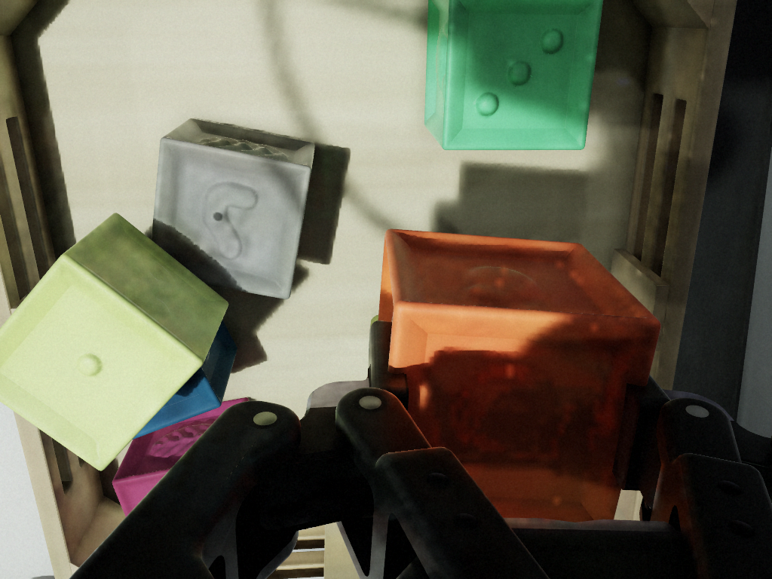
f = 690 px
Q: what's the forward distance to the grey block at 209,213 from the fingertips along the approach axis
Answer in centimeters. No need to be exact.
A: ~10 centimeters
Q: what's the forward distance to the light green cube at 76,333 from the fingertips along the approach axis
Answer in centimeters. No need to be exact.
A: ~4 centimeters
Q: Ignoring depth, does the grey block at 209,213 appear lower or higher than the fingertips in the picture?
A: higher
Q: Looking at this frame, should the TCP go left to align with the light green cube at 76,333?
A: yes
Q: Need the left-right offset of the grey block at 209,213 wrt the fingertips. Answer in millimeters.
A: left 88 millimeters
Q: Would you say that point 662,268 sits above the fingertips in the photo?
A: yes
